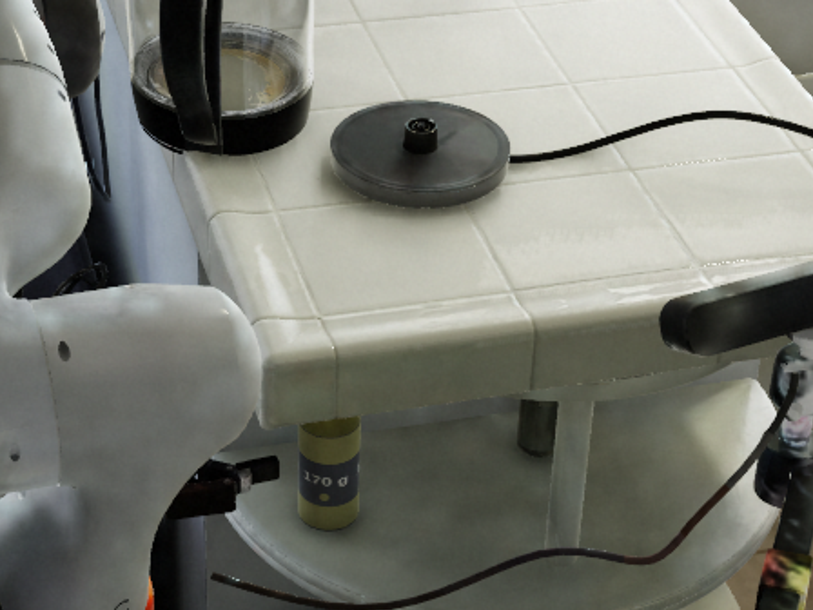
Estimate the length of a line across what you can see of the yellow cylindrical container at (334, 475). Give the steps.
Real span ~ 5.4 cm
Edges: (298, 475), (359, 475)
Span in pixels = 359 - 298 = 61 px
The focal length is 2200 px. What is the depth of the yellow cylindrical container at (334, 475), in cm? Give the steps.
Depth = focal length * real span / span in pixels = 2200 * 5.4 / 61 = 194.8 cm
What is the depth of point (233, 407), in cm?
126.5
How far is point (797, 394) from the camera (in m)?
1.218
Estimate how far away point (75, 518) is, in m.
1.293
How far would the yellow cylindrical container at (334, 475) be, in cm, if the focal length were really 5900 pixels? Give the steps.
Depth = focal length * real span / span in pixels = 5900 * 5.4 / 61 = 522.3 cm
